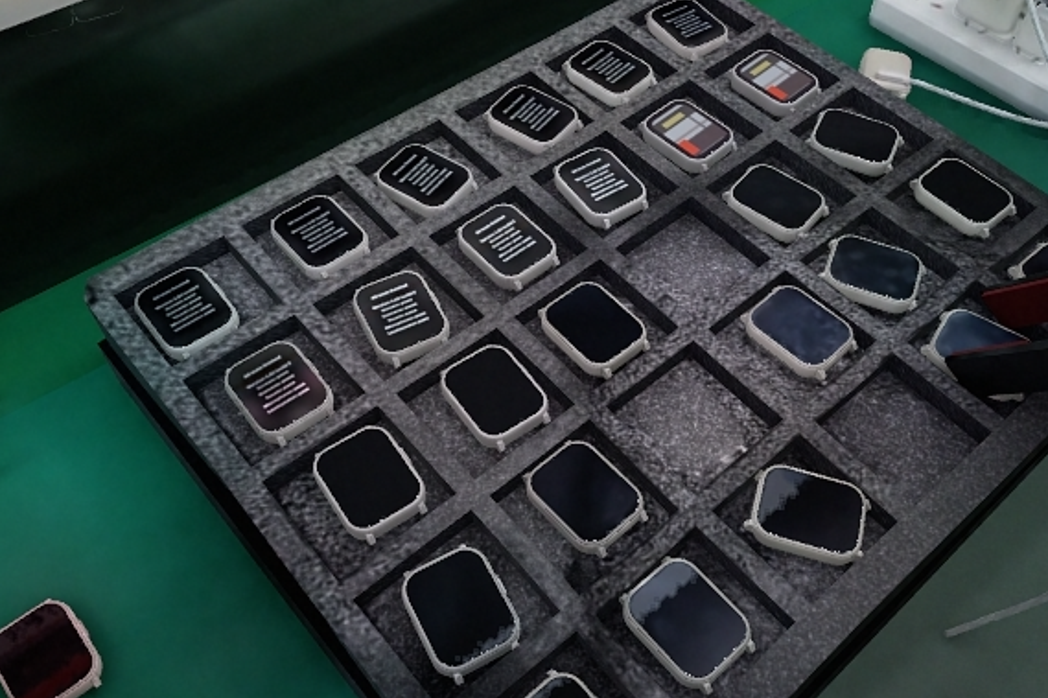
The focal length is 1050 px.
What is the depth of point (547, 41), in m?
0.647
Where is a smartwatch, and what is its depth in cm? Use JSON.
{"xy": [778, 326], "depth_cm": 51.9}
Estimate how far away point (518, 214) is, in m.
0.559
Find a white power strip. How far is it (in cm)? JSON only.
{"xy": [993, 61], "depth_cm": 72.5}
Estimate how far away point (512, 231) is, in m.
0.552
